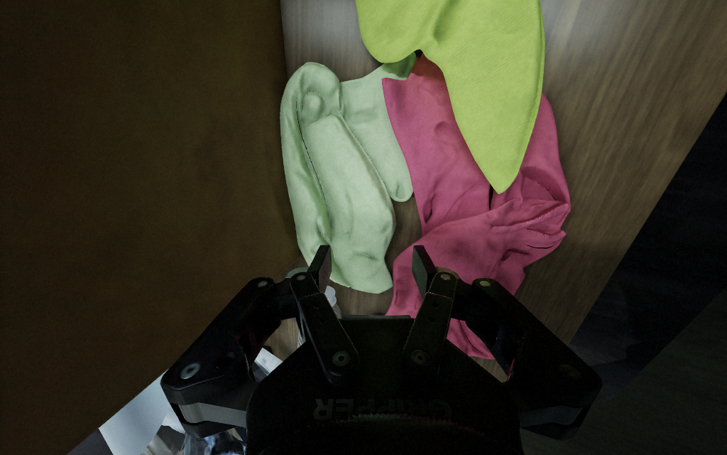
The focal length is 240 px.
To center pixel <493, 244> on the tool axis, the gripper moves 11.5 cm right and 1.6 cm down.
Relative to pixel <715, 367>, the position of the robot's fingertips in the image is higher.
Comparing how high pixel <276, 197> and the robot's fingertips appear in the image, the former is higher.
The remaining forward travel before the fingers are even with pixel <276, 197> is 10.7 cm.
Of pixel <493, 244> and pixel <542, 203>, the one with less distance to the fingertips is pixel <493, 244>.
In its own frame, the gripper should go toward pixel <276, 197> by 10.4 cm left and 1.1 cm up.
